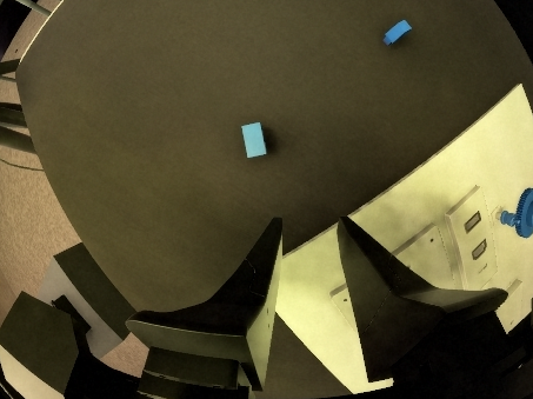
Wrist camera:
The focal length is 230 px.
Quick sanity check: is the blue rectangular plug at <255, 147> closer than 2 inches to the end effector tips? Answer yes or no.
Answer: no
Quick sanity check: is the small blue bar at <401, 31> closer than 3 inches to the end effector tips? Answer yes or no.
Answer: no
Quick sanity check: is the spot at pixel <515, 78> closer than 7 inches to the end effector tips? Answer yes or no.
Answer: no
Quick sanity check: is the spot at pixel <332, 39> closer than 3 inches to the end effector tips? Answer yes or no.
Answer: no
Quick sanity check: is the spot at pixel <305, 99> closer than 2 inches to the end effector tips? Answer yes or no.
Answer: no
